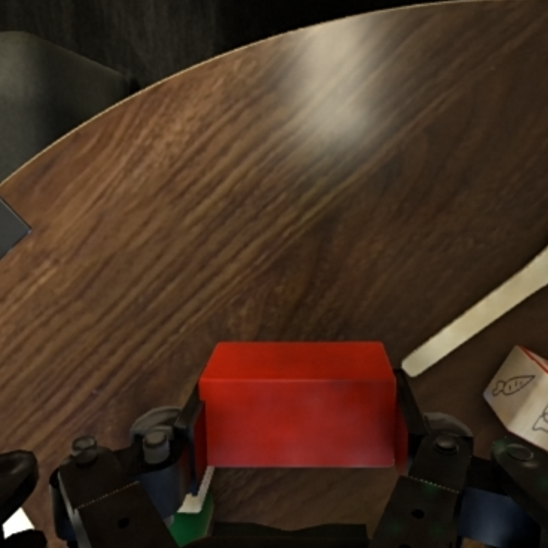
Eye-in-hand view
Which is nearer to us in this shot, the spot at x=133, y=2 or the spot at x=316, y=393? The spot at x=316, y=393.
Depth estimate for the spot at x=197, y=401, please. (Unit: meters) Approx. 0.143 metres.
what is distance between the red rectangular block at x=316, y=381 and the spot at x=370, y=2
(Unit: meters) Approx. 1.122 metres.
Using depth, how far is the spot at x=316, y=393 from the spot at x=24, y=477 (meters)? Approx. 0.075 metres.
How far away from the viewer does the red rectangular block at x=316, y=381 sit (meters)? Approx. 0.139 metres.
